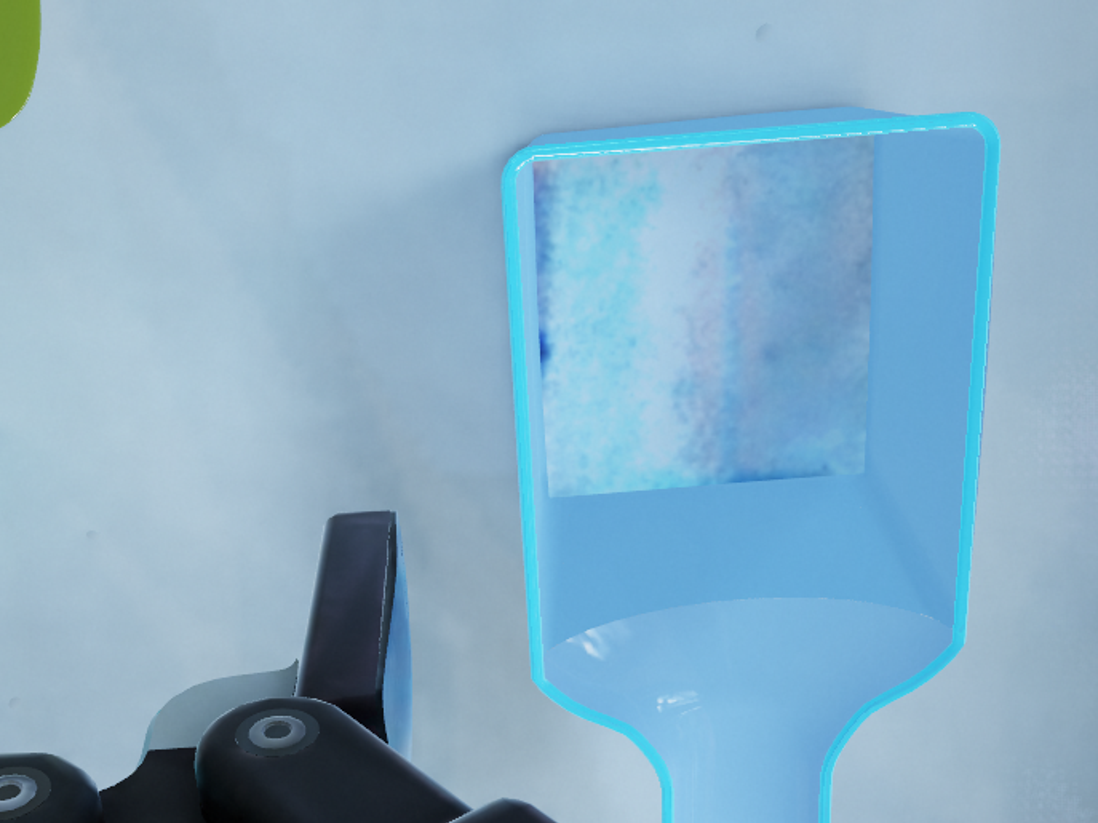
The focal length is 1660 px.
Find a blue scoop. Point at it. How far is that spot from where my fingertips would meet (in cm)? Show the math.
Where the fingertips would meet: at (774, 535), depth ~ 17.3 cm
Blue scoop: at (742, 430), depth ~ 25.1 cm
Forward = object depth - fingertip depth = 25.1 - 17.3 = 7.8 cm
Right of the fingertips ~ 1.0 cm
Down from the fingertips ~ -1.6 cm
Straight-line distance = sqrt(forward**2 + right**2 + down**2) = sqrt(7.8**2 + 1.0**2 + (-1.6)**2) = 8.0 cm
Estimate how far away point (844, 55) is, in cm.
23.2
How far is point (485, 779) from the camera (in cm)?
28.6
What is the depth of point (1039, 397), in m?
0.255
